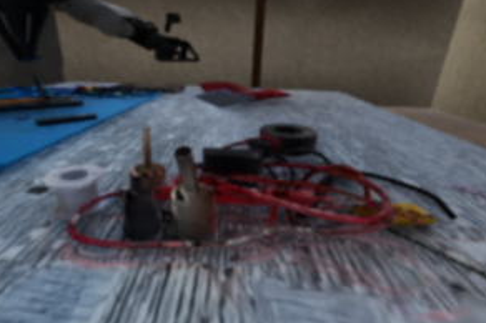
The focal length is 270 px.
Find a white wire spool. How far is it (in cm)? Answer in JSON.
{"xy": [84, 188], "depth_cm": 15.9}
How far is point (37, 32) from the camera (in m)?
0.394
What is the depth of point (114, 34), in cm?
91.0
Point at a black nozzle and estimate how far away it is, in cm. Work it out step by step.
Position in the image: (137, 217)
Edges: (141, 176), (141, 239)
Apparent size = 239 - 176 = 63 px
True size ≈ 3.3 cm
Distance from the camera = focal length × true size / apparent size = 270 × 3.3 / 63 = 14.1 cm
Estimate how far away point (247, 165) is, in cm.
19.4
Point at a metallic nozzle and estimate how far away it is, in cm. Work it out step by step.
Position in the image: (185, 198)
Edges: (189, 146), (189, 239)
Apparent size = 239 - 146 = 93 px
True size ≈ 4.9 cm
Distance from the camera = focal length × true size / apparent size = 270 × 4.9 / 93 = 14.2 cm
